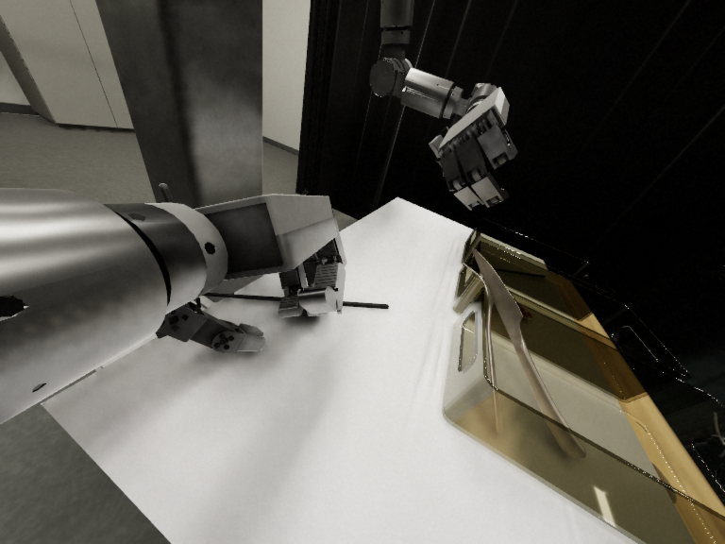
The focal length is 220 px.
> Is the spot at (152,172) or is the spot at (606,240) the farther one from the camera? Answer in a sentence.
Of the spot at (152,172) and the spot at (606,240), the one sitting further away is the spot at (606,240).
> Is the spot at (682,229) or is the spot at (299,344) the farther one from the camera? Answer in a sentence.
Of the spot at (682,229) and the spot at (299,344), the one sitting further away is the spot at (682,229).
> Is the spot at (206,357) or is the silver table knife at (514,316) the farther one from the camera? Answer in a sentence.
Of the spot at (206,357) and the silver table knife at (514,316), the one sitting further away is the silver table knife at (514,316).
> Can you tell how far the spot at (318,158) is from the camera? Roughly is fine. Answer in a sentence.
The spot at (318,158) sits 1.49 metres from the camera.
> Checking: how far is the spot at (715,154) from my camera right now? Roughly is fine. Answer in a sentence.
The camera is separated from the spot at (715,154) by 0.95 metres.
